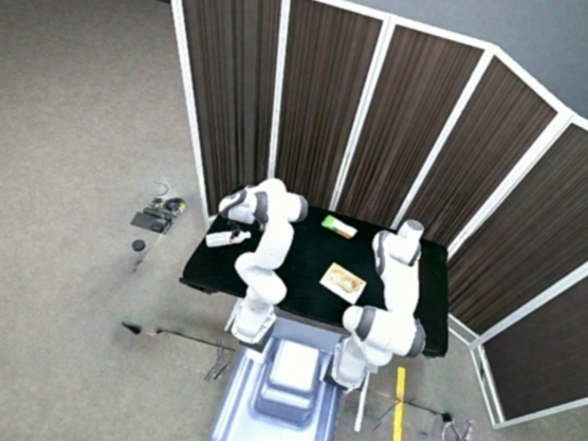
Query: Find the depth of the clear plastic water bottle at (220, 238). (in m) Leave out the unit.
Result: 1.87
Query: Please report the distance between the lens and the surface at (355, 384). (in m) Leave out the unit.
Result: 1.50
Query: How far is the clear plastic water bottle at (220, 238) located from the surface at (355, 384) in m? Leave out the unit.
Result: 0.99
Query: Which is the far one, the surface at (348, 111) or the surface at (506, 194)?
Result: surface at (348, 111)
Query: What's the camera depth reading for the surface at (540, 312) in m? Leave out the unit.
Result: 1.78
Query: What's the distance to the surface at (456, 51) from the camera position in m? Leave out the unit.
Result: 1.67
Query: What distance is the surface at (378, 31) from the camera at in m? Leave out the unit.
Result: 1.70
